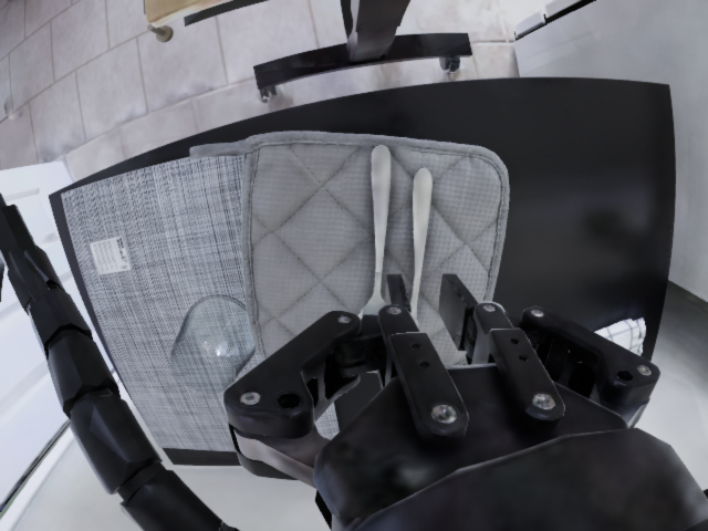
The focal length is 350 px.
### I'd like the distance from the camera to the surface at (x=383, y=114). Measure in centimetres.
34.4 cm

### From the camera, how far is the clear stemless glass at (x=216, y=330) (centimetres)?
32.2 cm

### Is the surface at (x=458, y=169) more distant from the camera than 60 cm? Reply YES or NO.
NO

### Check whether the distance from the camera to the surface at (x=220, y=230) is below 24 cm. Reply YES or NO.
NO

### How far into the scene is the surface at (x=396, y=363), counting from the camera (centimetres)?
9.4 cm

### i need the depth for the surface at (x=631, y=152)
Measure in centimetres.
35.4 cm

